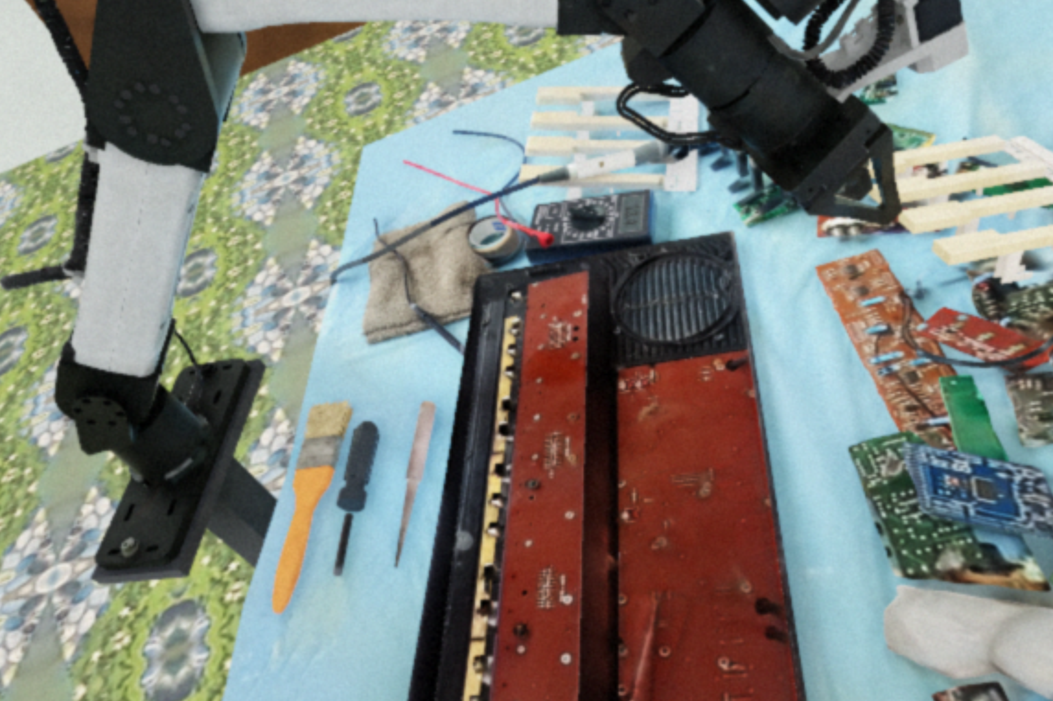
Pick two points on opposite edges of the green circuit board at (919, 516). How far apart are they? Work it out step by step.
True span ≈ 11.2 cm
Edges: (848, 447), (989, 584)
Span in the image = √((989 − 848)² + (584 − 447)²) = 197 px
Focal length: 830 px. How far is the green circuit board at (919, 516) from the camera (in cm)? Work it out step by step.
Distance from the camera = focal length × true span ÷ span in the image = 830 × 11.2 ÷ 197 = 47.2 cm
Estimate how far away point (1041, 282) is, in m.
0.569
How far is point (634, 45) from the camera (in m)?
0.472
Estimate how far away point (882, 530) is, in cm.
48.9
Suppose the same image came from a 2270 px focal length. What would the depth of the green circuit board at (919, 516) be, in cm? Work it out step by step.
Distance from the camera = focal length × true span ÷ span in the image = 2270 × 11.2 ÷ 197 = 129.1 cm
